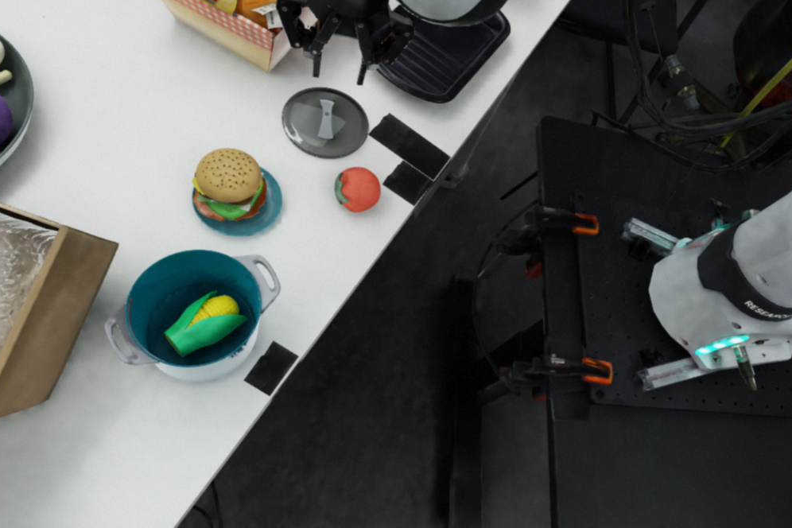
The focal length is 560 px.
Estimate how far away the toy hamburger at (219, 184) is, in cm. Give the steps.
Physical size: about 7.8 cm
Edges: (194, 186), (266, 182)
Size in pixels = sqrt((266 - 194)^2 + (186 - 182)^2) = 72 px
Depth = focal length * physical size / size in pixels = 560 * 7.8 / 72 = 60.7 cm
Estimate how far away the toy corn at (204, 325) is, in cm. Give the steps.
Physical size: about 4.4 cm
Edges: (190, 305), (216, 341)
Size in pixels = sqrt((216 - 190)^2 + (341 - 305)^2) = 44 px
Depth = focal length * physical size / size in pixels = 560 * 4.4 / 44 = 56.0 cm
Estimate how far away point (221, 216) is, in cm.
61.5
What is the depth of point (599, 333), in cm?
72.4
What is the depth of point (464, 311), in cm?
144.6
